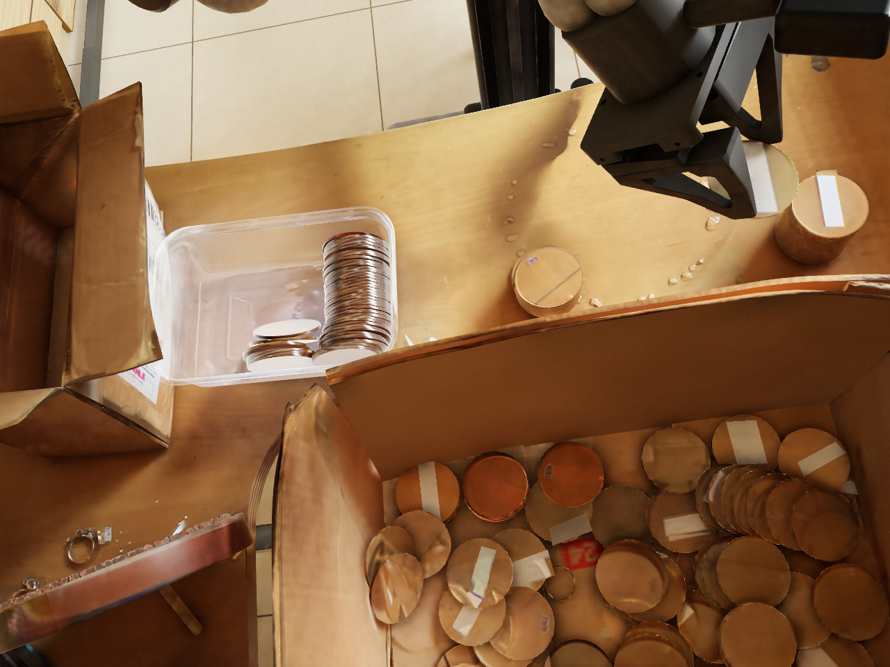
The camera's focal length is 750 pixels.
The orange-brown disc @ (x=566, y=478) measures 4.9 cm across.
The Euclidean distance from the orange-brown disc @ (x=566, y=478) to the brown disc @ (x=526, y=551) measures 6.2 cm.
